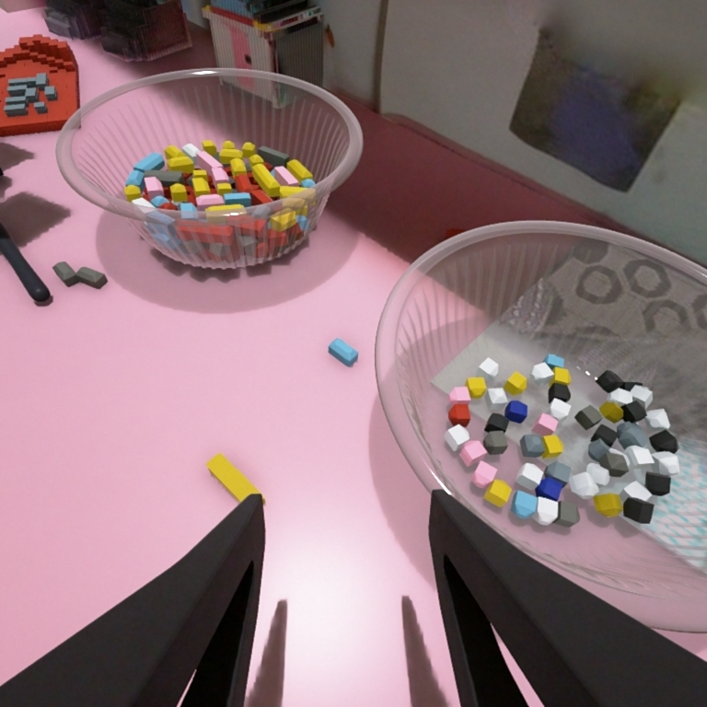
How far does the small blue block at (340, 345) lie from the point of view of this shot? Tell me briefly.
About 22.8 centimetres.
Is the small yellow block at (233, 480) less than 30 centimetres away from where the picture was taken? (Y/N)
Y
What distance is pixel (52, 129) from the camera at? Tell me briefly.
About 35.0 centimetres from the camera.
Can you measure the small yellow block at (233, 480) to the small blue block at (340, 345)? Tell me briefly.
Looks like 8.3 centimetres.
In terms of distance from the camera, does pixel (235, 471) exceed pixel (220, 638)? (Y/N)
Y
Tell me if pixel (457, 603) is nearer to the camera than 5 centimetres. (Y/N)
N
Need to know if pixel (205, 594) is further from the camera than pixel (322, 28). (Y/N)
N
